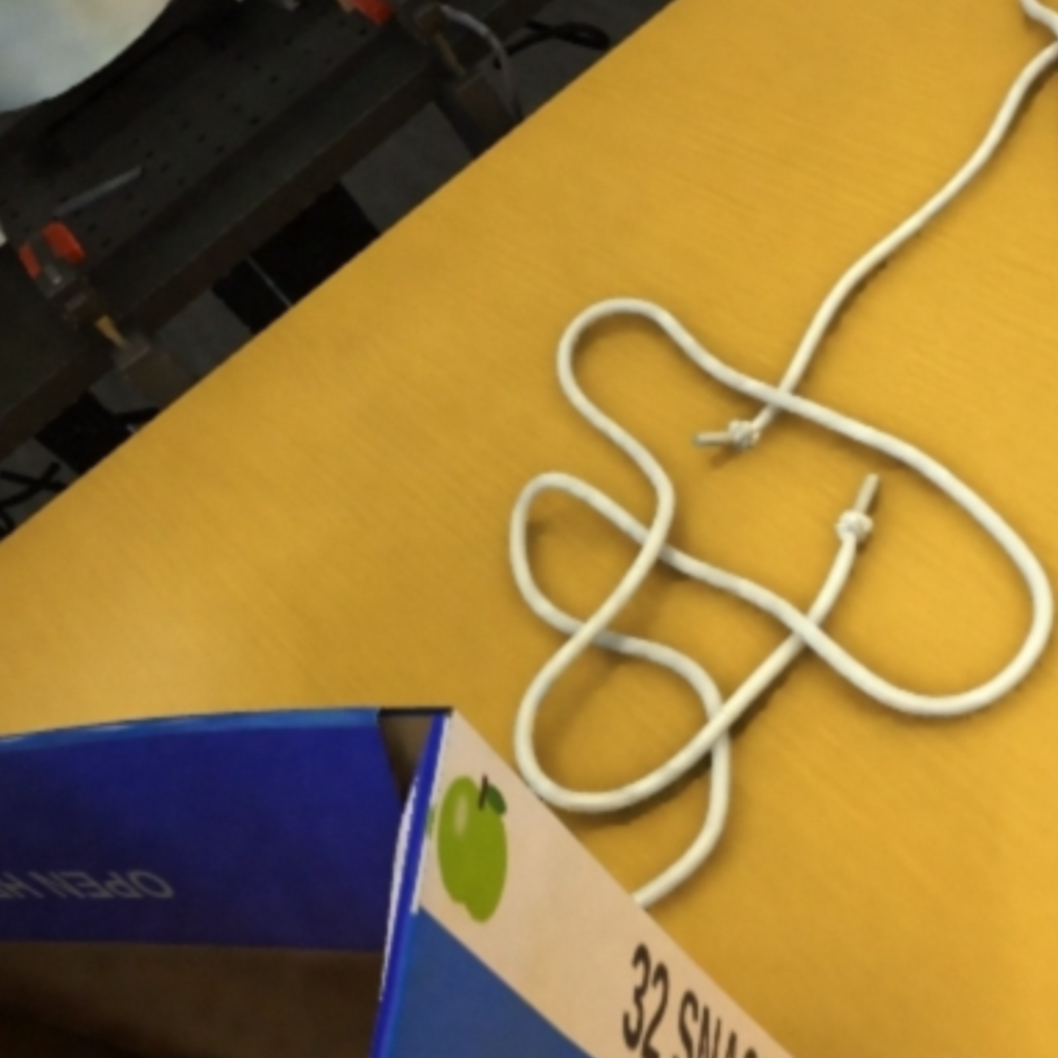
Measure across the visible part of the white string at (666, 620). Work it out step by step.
Physical size ≈ 17.0 cm
Edge pixels: (515, 761), (873, 429)
Apparent size = √((873 - 515)² + (761 - 429)²) = 488 px
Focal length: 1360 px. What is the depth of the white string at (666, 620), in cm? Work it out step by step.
Distance from the camera = focal length × physical size / apparent size = 1360 × 17.0 / 488 = 47.4 cm
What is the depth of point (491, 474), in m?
0.567
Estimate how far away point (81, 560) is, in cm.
63.9
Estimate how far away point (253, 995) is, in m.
0.351
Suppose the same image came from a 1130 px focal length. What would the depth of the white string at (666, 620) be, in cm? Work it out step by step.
Distance from the camera = focal length × physical size / apparent size = 1130 × 17.0 / 488 = 39.4 cm
